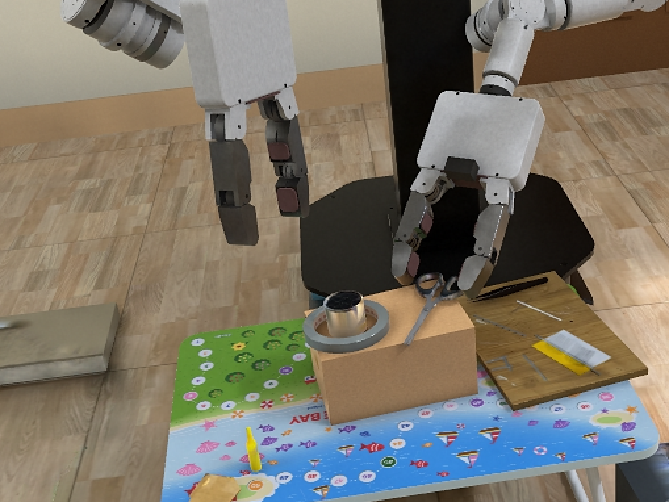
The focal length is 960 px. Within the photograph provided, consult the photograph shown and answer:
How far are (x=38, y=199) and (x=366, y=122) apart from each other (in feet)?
3.27

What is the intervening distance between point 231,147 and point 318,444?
39.9cm

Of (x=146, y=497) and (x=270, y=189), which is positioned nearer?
(x=146, y=497)

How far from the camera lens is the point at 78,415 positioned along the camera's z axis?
1833 millimetres

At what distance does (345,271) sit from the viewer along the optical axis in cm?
168.8

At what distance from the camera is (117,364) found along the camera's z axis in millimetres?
1971

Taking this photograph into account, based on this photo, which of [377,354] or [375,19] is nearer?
[377,354]

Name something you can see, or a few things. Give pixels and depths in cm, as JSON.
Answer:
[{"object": "carton", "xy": [362, 393], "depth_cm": 124.0}, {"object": "wooden board", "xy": [522, 379], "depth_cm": 127.4}, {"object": "flat box", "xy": [29, 358], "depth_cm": 196.1}]

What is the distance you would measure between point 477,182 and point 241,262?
3.464 ft

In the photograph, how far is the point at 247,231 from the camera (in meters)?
1.13

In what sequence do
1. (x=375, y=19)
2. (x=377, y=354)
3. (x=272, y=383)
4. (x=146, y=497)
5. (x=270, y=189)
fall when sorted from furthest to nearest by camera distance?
1. (x=375, y=19)
2. (x=270, y=189)
3. (x=146, y=497)
4. (x=272, y=383)
5. (x=377, y=354)

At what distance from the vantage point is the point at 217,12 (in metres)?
1.06

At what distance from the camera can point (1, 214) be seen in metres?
2.70

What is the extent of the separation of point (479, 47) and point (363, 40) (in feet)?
5.24

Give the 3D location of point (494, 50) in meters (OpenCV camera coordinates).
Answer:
(0.231, -0.288, 1.381)

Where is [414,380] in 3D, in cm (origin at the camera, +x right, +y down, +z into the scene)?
(10.5, 16.9, 124.6)

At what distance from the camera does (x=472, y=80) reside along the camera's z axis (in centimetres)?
159.0

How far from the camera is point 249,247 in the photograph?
2.35 meters
